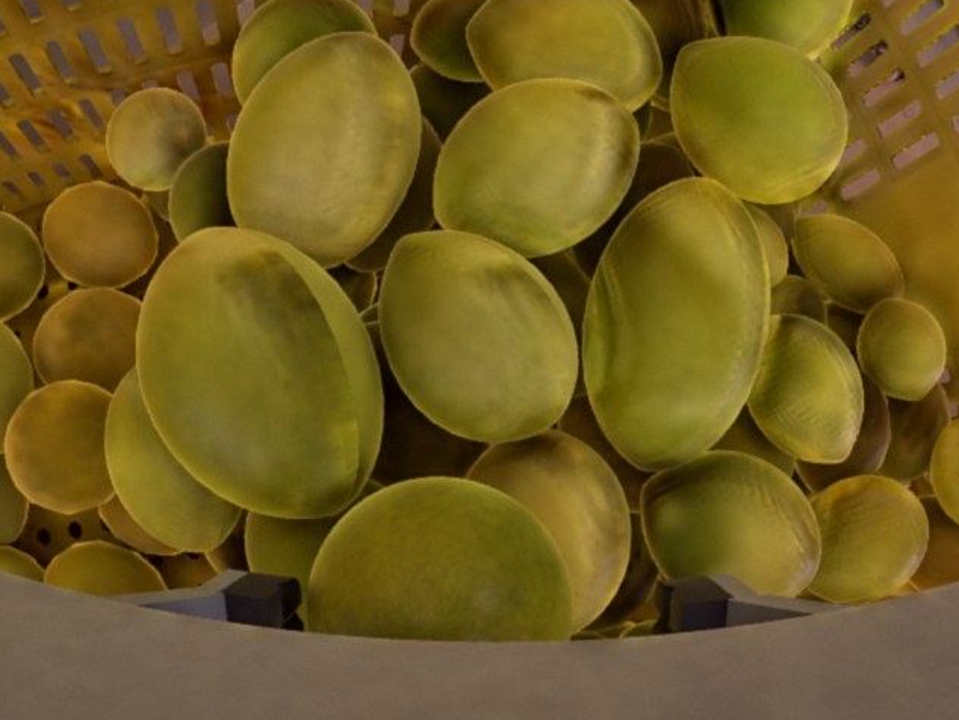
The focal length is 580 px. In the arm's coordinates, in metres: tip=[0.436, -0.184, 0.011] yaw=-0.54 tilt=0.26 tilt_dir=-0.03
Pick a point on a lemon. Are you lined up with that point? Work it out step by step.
Lemon: at (466, 301)
Where the gripper would land: (441, 576)
Offset right in the image ≈ -0.001 m
Offset up in the image ≈ 0.066 m
Image right, in the arm's axes = (cos(yaw), sin(yaw)) = (cos(-0.54), sin(-0.54)) = (0.858, -0.514)
Image up, in the arm's axes = (-sin(yaw), cos(yaw)) = (0.514, 0.858)
Move = offset right × image right + offset up × image up = -0.001 × (0.858, -0.514) + 0.066 × (0.514, 0.858) = (0.033, 0.057) m
Target = tip + move = (0.436, -0.184) + (0.033, 0.057) = (0.469, -0.127) m
Length of the move = √(0.033² + 0.057²) = 0.066 m
Lined up (within 0.02 m)? 0.066 ≥ 0.02, so no
